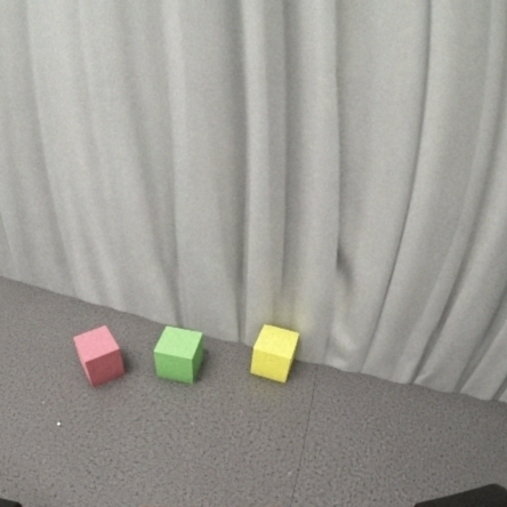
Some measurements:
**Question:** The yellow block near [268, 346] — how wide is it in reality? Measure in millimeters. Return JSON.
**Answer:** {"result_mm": 57}

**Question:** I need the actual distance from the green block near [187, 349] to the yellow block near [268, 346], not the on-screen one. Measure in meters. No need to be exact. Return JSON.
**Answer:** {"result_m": 0.11}

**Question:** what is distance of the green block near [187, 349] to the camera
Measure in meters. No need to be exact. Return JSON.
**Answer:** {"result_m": 0.48}

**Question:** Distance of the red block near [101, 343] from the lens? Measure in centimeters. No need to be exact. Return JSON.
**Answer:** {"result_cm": 48}

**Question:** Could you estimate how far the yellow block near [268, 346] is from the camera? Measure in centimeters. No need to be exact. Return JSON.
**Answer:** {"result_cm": 49}

